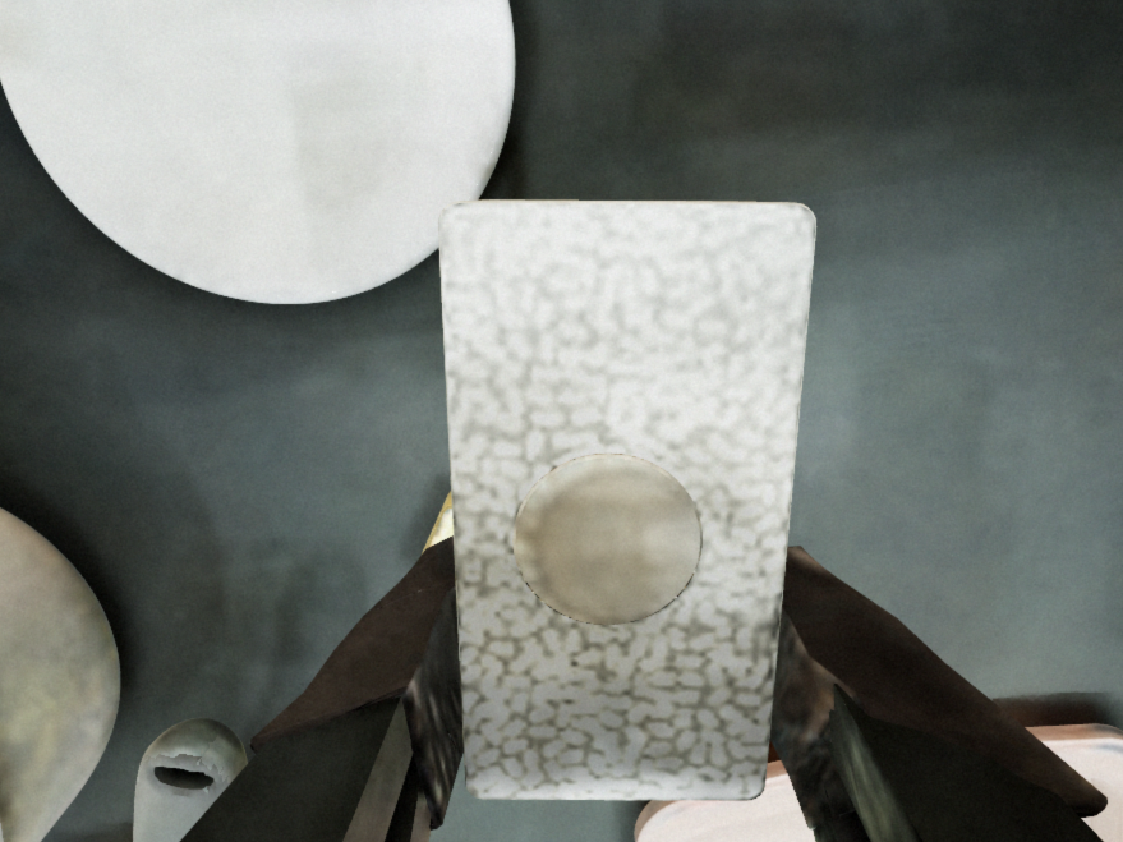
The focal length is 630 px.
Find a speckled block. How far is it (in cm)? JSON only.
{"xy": [659, 673], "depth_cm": 7.2}
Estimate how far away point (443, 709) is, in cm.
7.2
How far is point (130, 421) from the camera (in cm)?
15.1
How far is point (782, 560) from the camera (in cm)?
6.9
